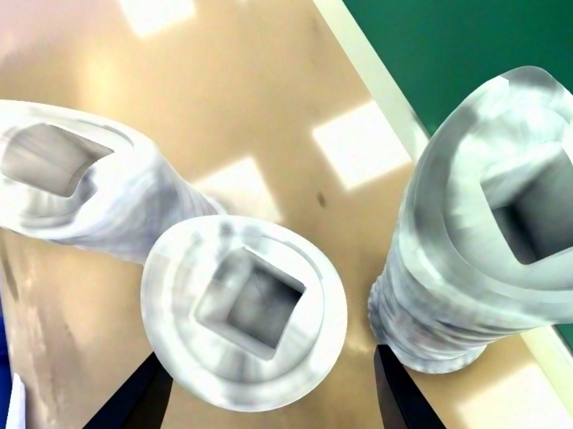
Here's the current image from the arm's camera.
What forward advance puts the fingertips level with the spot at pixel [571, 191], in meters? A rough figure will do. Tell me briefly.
Roughly 0.01 meters.

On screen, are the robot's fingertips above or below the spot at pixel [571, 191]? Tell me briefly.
In the image, the robot's fingertips are below the spot at pixel [571, 191].

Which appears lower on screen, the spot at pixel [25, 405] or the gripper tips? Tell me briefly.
In the photo, the spot at pixel [25, 405] appears lower than the gripper tips.

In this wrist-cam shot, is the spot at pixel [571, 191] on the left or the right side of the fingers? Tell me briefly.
Right for the spot at pixel [571, 191].

